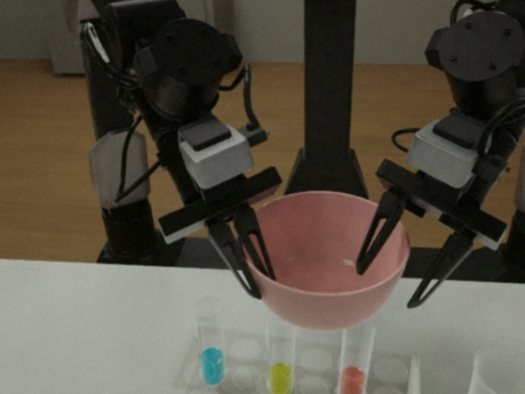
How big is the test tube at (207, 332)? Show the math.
True span ≈ 5.9 cm
Edge pixels: (206, 296), (208, 354)
Span in pixels = √((208 - 206)² + (354 - 296)²) = 58 px
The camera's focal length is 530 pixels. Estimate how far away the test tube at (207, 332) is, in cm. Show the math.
Depth = focal length × true span / span in pixels = 530 × 5.9 / 58 = 53.9 cm
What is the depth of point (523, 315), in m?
0.671
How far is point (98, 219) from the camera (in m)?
2.170
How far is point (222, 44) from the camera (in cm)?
39.2
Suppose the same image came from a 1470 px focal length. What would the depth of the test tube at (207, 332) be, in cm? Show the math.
Depth = focal length × true span / span in pixels = 1470 × 5.9 / 58 = 149.5 cm
